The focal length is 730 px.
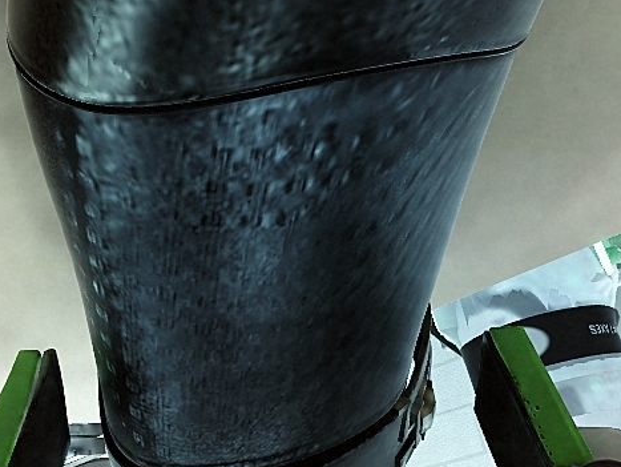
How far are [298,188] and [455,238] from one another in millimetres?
199

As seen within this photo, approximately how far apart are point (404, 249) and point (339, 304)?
1.5 centimetres

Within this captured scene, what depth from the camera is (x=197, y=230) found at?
0.325ft

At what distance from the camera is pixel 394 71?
0.09 meters

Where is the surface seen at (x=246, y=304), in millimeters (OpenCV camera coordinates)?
(-10, 11, 110)

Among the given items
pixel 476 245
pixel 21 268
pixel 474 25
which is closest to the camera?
pixel 474 25

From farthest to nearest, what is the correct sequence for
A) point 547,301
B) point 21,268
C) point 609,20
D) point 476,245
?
1. point 547,301
2. point 476,245
3. point 21,268
4. point 609,20

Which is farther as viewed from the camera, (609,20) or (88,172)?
(609,20)

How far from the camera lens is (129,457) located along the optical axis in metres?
0.14

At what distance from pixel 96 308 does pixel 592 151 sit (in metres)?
0.18

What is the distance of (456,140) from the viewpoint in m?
0.12

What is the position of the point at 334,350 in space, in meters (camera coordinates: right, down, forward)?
(0.004, 0.020, 0.124)

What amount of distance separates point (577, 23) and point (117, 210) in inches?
4.87

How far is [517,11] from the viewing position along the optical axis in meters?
0.10

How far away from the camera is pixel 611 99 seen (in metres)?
0.21

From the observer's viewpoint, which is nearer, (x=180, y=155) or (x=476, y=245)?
(x=180, y=155)

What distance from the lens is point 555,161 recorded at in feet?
0.79

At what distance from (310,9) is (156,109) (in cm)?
2.2

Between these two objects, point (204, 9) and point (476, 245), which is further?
point (476, 245)

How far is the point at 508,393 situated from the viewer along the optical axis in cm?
13.3

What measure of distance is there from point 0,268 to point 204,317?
139 mm

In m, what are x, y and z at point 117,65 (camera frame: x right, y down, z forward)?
(-0.022, -0.019, 0.081)

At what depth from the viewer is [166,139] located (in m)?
0.09
